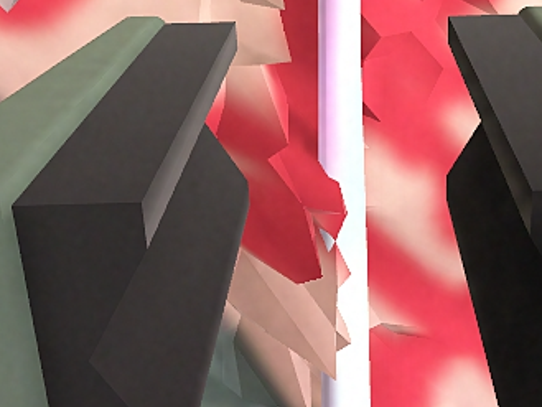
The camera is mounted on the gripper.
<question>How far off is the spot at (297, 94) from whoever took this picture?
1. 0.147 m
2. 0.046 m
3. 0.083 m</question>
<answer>1. 0.147 m</answer>
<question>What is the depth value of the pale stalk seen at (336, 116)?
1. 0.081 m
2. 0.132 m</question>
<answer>2. 0.132 m</answer>
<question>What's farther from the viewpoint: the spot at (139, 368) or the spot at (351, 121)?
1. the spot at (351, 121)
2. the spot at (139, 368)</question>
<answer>1. the spot at (351, 121)</answer>
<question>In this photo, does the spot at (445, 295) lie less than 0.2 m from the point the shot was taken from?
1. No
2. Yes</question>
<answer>2. Yes</answer>
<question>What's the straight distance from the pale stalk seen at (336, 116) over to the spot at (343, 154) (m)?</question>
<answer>0.005 m.</answer>
